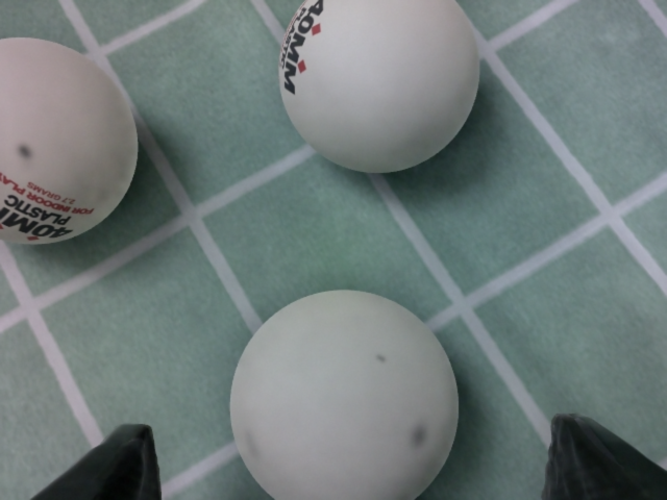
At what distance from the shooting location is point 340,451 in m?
0.107

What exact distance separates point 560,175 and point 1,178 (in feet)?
0.373

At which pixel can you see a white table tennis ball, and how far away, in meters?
[353, 68], 0.125 meters

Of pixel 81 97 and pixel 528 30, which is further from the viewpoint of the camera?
pixel 528 30

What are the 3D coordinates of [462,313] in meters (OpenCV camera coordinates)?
(0.027, 0.013, 0.149)

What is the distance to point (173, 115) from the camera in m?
0.164

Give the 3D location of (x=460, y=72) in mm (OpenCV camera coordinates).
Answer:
(23, -32, 130)

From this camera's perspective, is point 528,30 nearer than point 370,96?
No

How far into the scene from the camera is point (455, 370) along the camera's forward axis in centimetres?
14.7

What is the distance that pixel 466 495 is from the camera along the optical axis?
141mm

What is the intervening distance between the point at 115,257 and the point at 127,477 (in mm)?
70

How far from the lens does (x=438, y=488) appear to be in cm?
14.1

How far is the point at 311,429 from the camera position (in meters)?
0.108

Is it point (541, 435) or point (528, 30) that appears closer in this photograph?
point (541, 435)

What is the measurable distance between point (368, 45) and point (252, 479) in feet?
0.285

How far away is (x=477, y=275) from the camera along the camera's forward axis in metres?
0.152

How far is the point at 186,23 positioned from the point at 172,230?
0.052 meters

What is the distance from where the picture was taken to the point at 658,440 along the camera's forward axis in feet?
0.467
